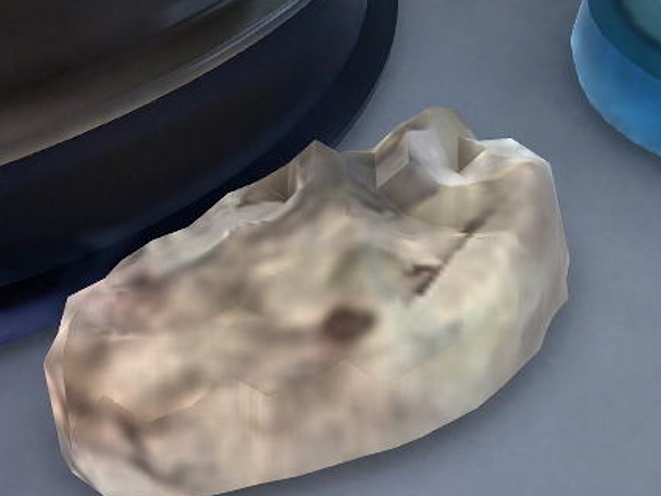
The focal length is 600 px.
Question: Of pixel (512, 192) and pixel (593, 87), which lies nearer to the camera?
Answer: pixel (512, 192)

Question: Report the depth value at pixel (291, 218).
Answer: around 183 mm

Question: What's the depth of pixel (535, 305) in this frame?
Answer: around 190 mm

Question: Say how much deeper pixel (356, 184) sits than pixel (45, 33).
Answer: around 31 mm

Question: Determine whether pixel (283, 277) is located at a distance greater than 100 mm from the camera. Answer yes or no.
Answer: yes

